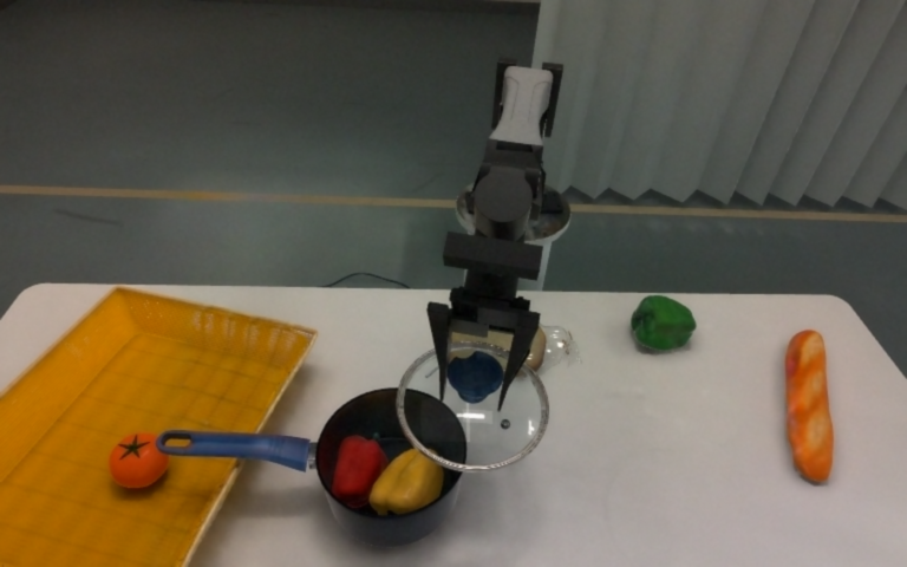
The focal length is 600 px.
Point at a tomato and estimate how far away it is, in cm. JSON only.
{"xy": [142, 463], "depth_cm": 69.2}
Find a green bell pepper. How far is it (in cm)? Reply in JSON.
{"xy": [671, 320], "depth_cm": 91.0}
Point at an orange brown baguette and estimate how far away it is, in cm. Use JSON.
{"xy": [810, 428], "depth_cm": 81.1}
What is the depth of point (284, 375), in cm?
85.6
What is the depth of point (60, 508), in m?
0.695
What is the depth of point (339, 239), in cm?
233.0
